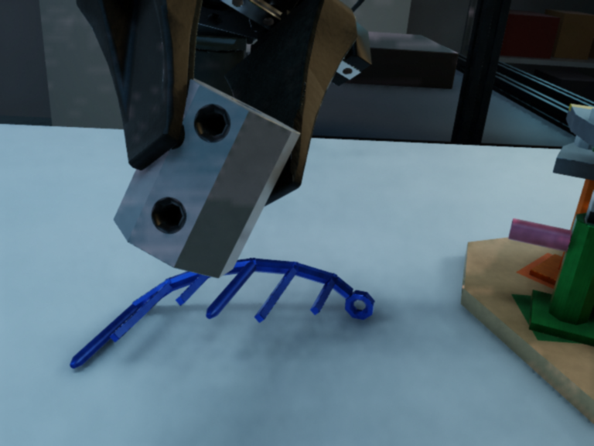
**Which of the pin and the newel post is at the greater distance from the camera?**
The pin

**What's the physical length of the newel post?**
~5.1 centimetres

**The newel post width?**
~3.5 centimetres

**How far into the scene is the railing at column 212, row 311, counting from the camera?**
~27.6 centimetres

